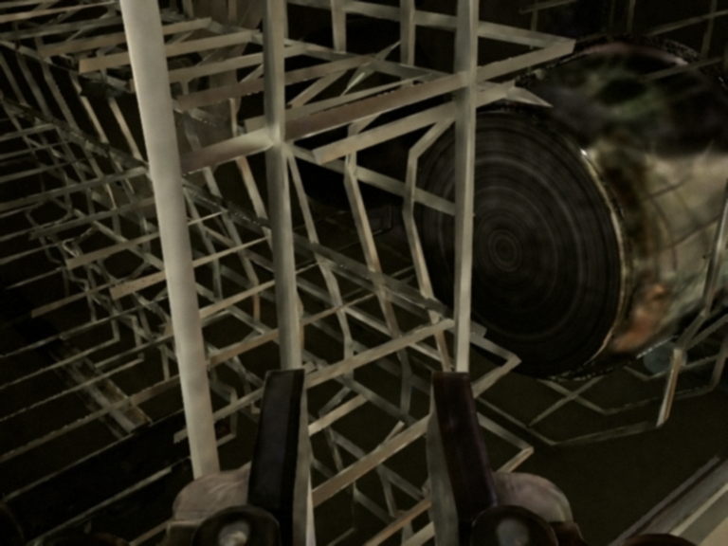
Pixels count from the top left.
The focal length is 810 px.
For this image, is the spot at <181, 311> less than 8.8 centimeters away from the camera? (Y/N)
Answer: N.
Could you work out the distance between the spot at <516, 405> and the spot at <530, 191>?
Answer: 20.9 centimeters.
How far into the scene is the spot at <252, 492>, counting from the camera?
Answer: 12.4 centimeters.
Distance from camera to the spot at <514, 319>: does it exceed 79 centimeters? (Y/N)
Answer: N.
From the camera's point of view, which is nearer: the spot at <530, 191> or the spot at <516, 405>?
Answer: The spot at <530, 191>.
